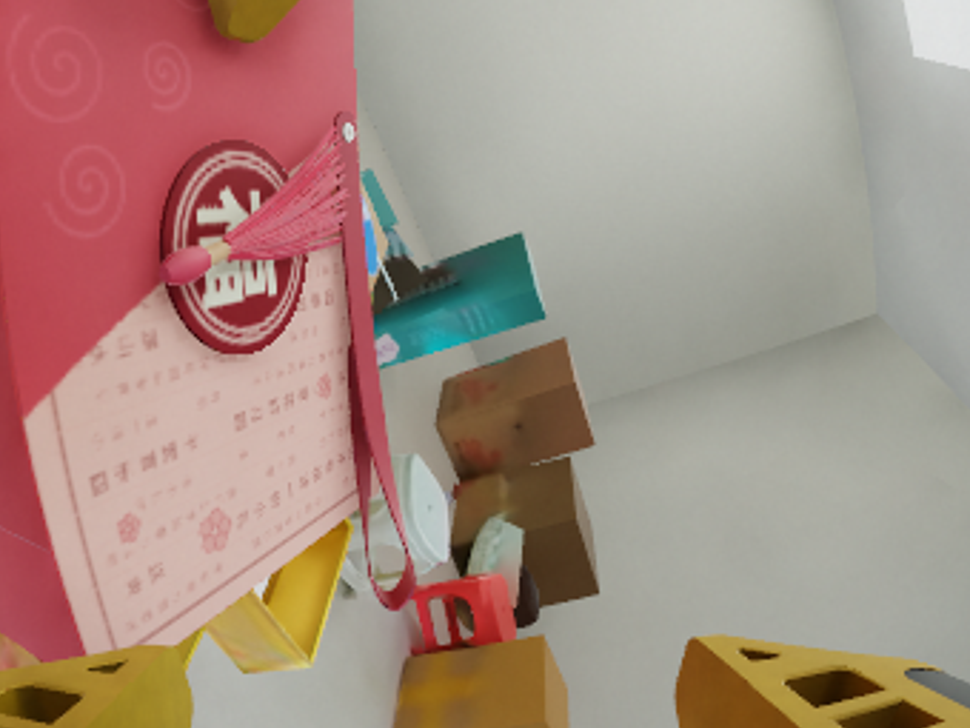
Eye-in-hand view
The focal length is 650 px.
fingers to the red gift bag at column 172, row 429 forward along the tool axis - 6 cm
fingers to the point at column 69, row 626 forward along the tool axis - 2 cm
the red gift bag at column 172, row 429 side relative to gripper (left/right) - left
